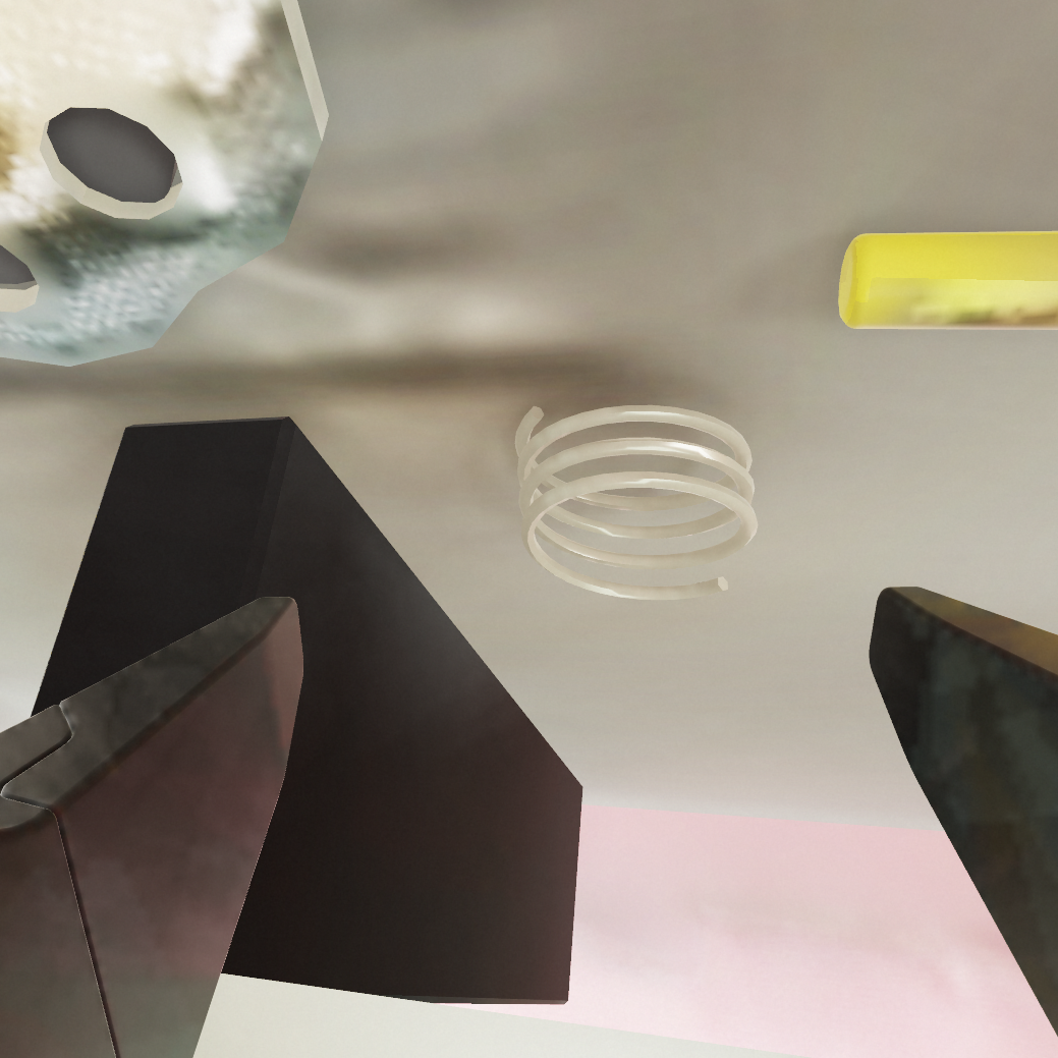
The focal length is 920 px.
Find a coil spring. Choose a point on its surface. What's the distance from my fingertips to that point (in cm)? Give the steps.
Where the fingertips would meet: pixel (584, 634), depth ≈ 11.1 cm
Coil spring: pixel (736, 467), depth ≈ 15.1 cm
Forward = object depth - fingertip depth = 15.1 - 11.1 = 4.0 cm
Right of the fingertips ≈ 3.0 cm
Down from the fingertips ≈ -2.3 cm
Distance = √(forward² + right² + down²) = √(4.0² + 3.0² + (-2.3)²) = 5.5 cm
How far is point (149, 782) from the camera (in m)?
0.071
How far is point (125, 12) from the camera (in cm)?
8.7
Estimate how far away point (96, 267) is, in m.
0.122
